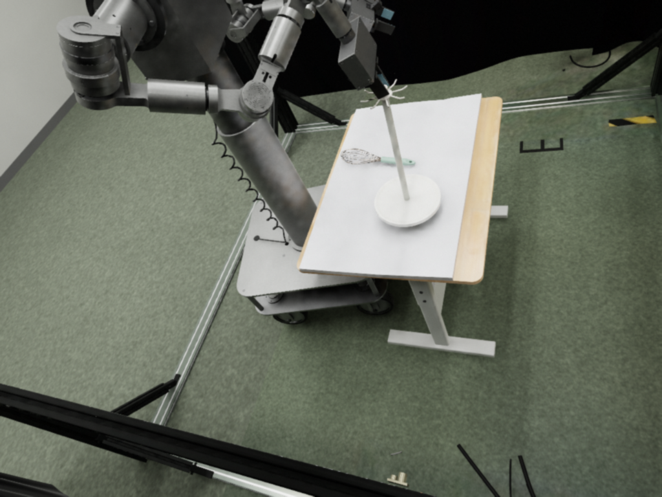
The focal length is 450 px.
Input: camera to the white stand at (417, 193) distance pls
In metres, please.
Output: Approximately 1.42 m.
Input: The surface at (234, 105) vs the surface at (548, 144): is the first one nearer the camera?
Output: Yes.
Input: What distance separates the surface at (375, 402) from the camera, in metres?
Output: Approximately 1.78 m.
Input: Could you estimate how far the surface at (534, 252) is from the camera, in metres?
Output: Approximately 1.92 m.
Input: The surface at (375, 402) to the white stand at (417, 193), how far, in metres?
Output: Approximately 0.87 m.
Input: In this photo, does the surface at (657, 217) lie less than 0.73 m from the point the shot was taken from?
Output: No.
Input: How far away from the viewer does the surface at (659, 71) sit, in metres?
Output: Approximately 2.05 m.
